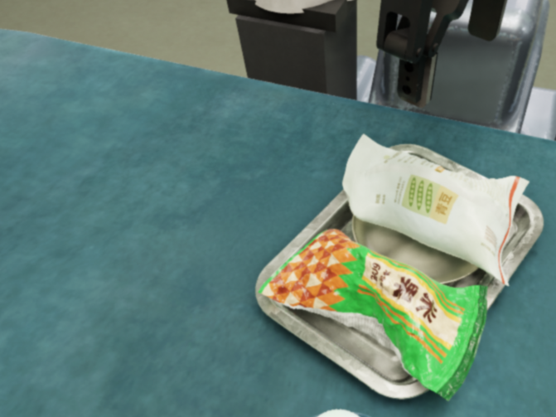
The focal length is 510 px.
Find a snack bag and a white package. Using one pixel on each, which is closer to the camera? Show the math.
Snack bag: pixel (446, 318), depth ~ 38.9 cm
White package: pixel (407, 196), depth ~ 44.6 cm
Depths: 38.9 < 44.6
Closer to the camera: snack bag
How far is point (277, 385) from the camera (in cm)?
42.2
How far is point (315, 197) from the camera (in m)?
0.538
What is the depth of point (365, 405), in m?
0.409
